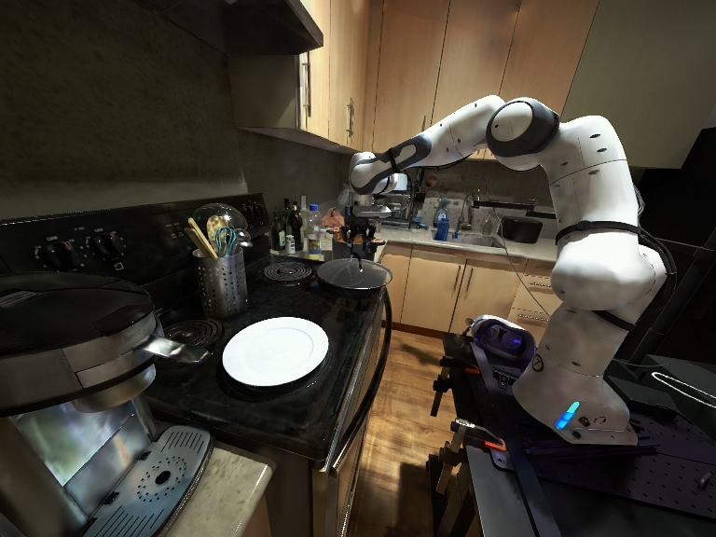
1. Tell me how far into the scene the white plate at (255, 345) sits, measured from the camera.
55.6 centimetres.
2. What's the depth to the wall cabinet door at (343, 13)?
115.1 centimetres.
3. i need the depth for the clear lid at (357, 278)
88.9 centimetres.
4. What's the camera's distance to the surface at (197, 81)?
80.3 centimetres.
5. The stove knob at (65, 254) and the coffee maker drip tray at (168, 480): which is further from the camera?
The stove knob.
